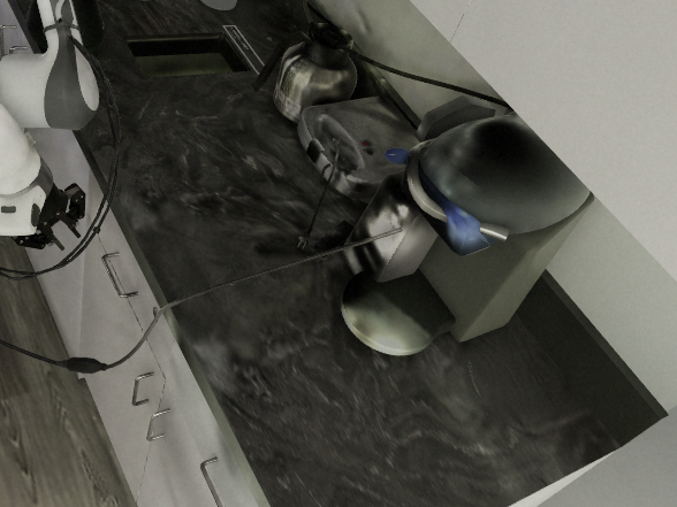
Prompt: Work out how far the steel coffee carafe at pixel (318, 66) is from the camera's viewpoint.
[A] 137.2cm
[B] 64.2cm
Response: A

Prompt: what depth is the dark grey appliance at pixel (486, 176) at
[A] 56.1cm
[B] 32.8cm
[C] 96.0cm
Response: C

Prompt: distance from camera to point (297, 312)?
[A] 235.1cm
[B] 110.0cm
Response: B

Prompt: Tell me how far it is between point (548, 41) and the dark grey appliance at pixel (486, 176).
[A] 13.3cm
[B] 23.6cm
[C] 7.5cm
[D] 41.8cm
Response: B

Prompt: Relative to the camera, is point (548, 41) farther off than point (530, 463)?
[A] No
[B] Yes
Response: A

Prompt: between point (241, 113) and point (36, 121) which is further from camera
[A] point (241, 113)
[B] point (36, 121)
Response: A

Prompt: How do point (261, 133) and point (246, 237) compare, which is closer to the camera?
[A] point (261, 133)
[B] point (246, 237)
Response: B

